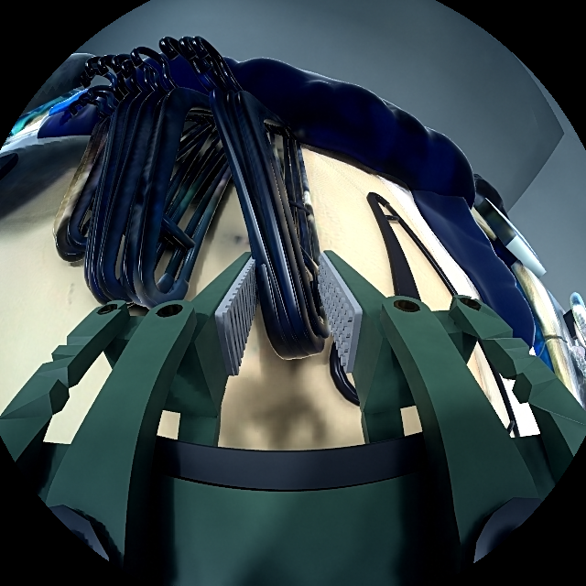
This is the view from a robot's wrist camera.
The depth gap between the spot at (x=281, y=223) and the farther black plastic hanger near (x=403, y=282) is 60 mm.
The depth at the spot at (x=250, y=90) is 261 mm.
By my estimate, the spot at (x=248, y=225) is 105 mm from the camera.
